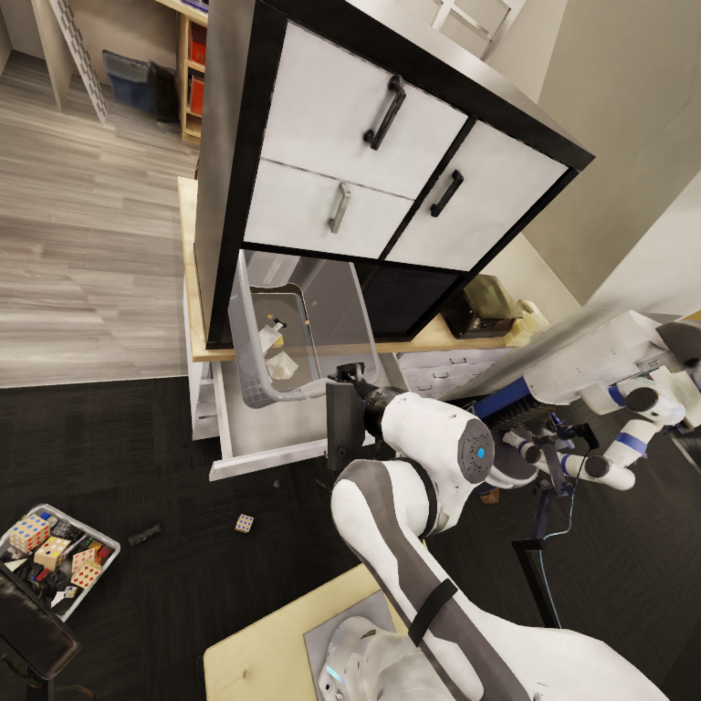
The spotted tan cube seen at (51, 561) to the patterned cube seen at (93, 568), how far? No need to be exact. Approximately 15 centimetres.
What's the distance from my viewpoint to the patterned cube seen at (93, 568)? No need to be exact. 102 centimetres.
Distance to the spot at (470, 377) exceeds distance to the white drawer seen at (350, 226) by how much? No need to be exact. By about 122 centimetres.
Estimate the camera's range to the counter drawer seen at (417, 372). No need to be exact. Looks like 153 centimetres.
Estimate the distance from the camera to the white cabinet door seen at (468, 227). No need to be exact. That's 79 centimetres.
